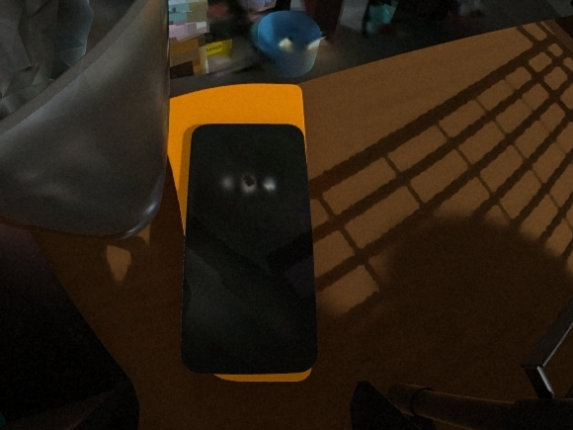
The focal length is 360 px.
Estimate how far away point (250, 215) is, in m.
0.199
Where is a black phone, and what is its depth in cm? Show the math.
Position in the image: (266, 279)
Edge pixels: (183, 249), (313, 249)
Span in pixels = 313 − 183 = 130 px
True span ≈ 7.0 cm
Depth = focal length × true span ÷ span in pixels = 360 × 7.0 ÷ 130 = 19.4 cm
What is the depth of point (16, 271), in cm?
16.0
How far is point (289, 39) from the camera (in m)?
1.098
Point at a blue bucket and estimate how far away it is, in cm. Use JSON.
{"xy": [285, 37], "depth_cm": 110.2}
